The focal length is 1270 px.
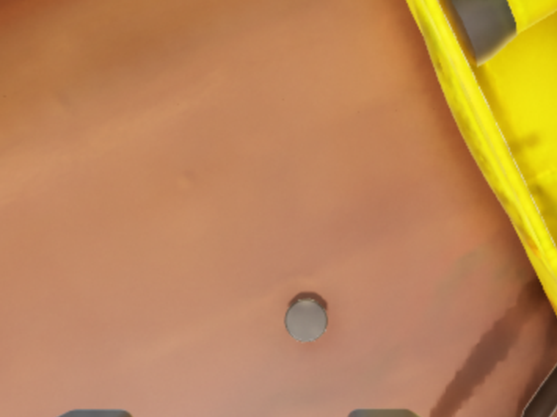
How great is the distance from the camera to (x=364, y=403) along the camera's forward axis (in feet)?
0.67

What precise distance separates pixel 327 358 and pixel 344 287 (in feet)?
0.04

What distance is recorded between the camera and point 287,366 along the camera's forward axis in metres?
0.20

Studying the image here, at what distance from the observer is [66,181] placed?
20.7cm

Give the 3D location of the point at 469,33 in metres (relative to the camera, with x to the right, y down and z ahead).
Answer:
(0.029, -0.027, 0.192)

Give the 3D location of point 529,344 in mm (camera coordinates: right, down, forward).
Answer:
(41, 22, 203)

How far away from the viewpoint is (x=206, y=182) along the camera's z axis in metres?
0.21

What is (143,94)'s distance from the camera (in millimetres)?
208

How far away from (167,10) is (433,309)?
2.58 inches

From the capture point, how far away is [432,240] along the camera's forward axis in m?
0.20

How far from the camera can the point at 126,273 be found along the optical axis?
0.676 feet

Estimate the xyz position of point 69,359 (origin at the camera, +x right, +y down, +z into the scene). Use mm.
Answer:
(-34, 25, 205)

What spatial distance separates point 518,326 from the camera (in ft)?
0.67

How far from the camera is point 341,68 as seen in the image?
0.679 feet

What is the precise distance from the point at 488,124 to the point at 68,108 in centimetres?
6.8
